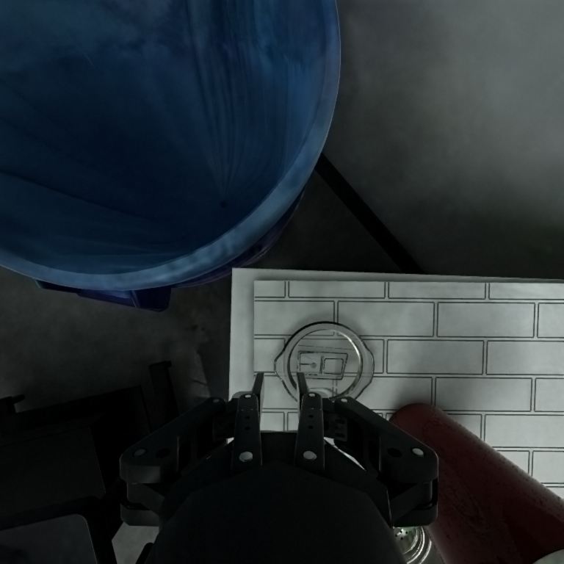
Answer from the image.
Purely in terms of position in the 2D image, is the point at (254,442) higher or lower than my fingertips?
The point at (254,442) is lower in the 2D image.
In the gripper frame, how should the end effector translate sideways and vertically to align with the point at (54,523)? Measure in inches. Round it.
It's 11 in to the left and 8 in down.
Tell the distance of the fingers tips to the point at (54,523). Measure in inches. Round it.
Something like 14 in.
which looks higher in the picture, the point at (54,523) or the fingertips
The fingertips are higher in the picture.
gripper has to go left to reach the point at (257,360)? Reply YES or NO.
YES
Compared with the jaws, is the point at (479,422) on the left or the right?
Right, judging by the image.
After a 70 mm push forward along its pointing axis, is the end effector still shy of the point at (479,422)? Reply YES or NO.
NO
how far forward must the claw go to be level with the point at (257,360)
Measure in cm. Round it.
It's 5 cm.
